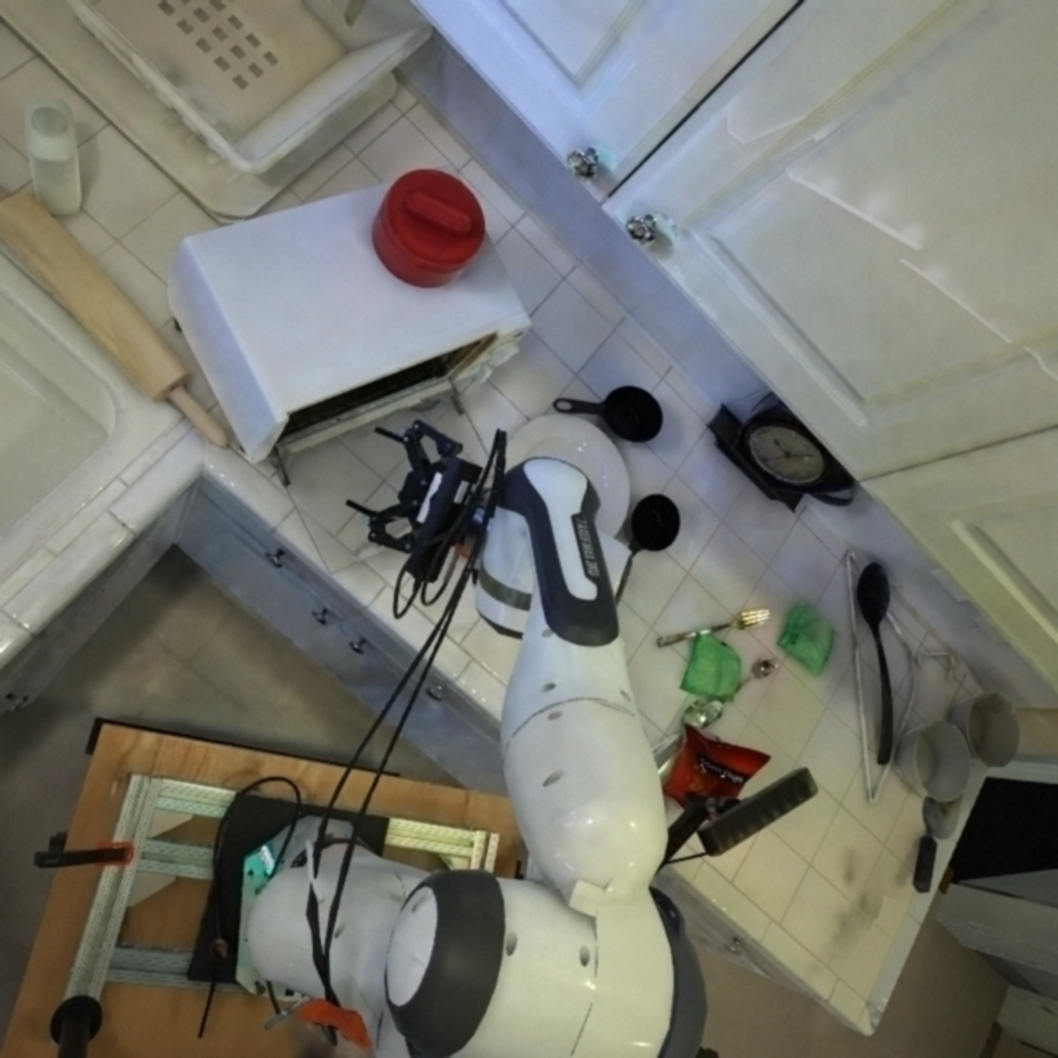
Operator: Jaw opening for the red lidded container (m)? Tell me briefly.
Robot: roughly 0.119 meters
